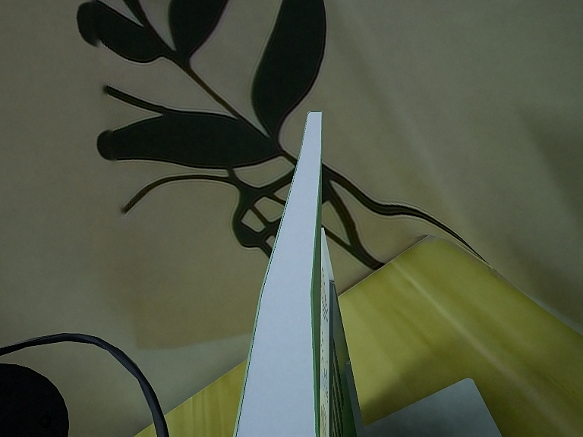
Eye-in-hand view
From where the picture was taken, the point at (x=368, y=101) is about 440 mm away.
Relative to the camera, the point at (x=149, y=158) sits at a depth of 482 mm.
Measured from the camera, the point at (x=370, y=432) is 377 mm away.
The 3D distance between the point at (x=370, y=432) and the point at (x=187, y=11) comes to 381 mm.
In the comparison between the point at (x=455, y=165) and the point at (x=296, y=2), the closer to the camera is the point at (x=455, y=165).
